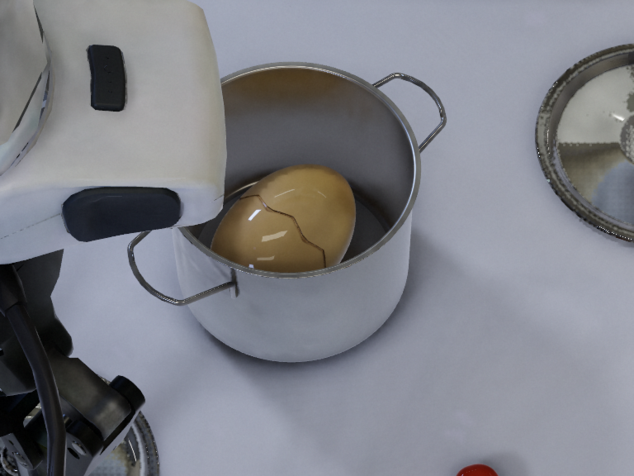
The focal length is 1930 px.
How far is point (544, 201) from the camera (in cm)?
76.9
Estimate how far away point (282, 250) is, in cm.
70.7
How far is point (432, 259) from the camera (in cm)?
75.4
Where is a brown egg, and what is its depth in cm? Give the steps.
Pixel: (314, 206)
Edges: (272, 172), (352, 236)
Apparent size = √((352 − 272)² + (236 − 172)²) = 102 px
Actual size ≈ 3.8 cm
Distance from the camera = focal length × actual size / apparent size = 1930 × 3.8 / 102 = 71.9 cm
